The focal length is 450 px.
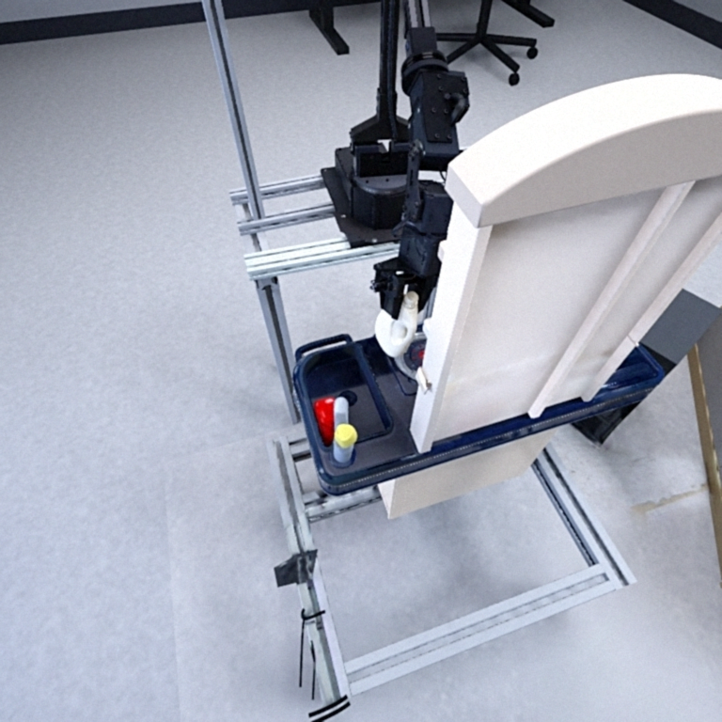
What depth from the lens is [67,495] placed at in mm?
1019

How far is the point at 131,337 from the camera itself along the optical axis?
1294 mm

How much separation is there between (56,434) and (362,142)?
102.3 cm

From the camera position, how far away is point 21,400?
116.8 cm

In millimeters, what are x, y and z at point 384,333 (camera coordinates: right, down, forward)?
(28, -33, 535)

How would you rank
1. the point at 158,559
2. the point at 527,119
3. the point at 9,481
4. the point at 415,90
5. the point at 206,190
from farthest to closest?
the point at 206,190, the point at 9,481, the point at 158,559, the point at 415,90, the point at 527,119

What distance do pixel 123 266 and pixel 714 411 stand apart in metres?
1.736

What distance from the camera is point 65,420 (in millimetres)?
1133

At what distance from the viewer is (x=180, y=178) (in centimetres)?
177.1

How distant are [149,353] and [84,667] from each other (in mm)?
733

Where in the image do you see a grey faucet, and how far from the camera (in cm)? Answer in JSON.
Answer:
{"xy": [348, 433], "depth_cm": 45.9}

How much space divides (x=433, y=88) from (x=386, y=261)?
0.518ft

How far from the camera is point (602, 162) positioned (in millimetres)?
245

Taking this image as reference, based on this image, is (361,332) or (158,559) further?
(361,332)

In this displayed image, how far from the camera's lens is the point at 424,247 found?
0.433 metres

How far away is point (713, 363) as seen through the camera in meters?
1.124

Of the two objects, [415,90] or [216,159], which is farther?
[216,159]

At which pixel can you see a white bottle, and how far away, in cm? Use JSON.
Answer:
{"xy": [385, 330], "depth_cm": 52.9}

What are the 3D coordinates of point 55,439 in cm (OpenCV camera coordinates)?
(-75.5, 19.4, 110.3)
